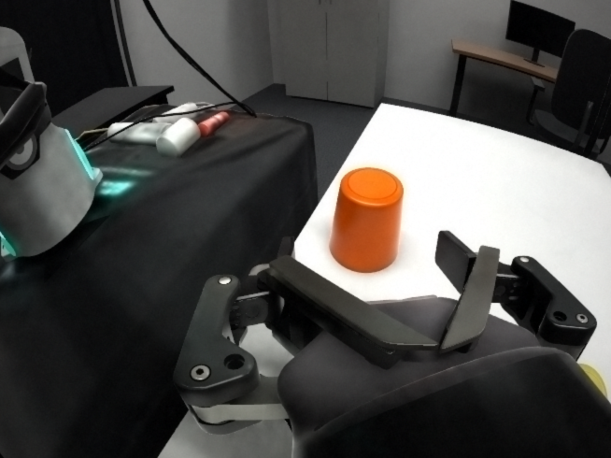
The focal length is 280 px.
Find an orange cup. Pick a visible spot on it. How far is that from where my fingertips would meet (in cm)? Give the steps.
Where the fingertips would meet: pixel (366, 240), depth ≈ 16.9 cm
Orange cup: pixel (378, 223), depth ≈ 23.7 cm
Forward = object depth - fingertip depth = 23.7 - 16.9 = 6.8 cm
Right of the fingertips ≈ 2.3 cm
Down from the fingertips ≈ -0.4 cm
Distance = √(forward² + right² + down²) = √(6.8² + 2.3² + (-0.4)²) = 7.2 cm
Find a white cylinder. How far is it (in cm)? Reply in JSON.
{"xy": [176, 147], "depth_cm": 34.1}
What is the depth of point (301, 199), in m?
0.445
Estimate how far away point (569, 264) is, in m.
0.251
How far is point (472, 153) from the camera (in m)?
0.448
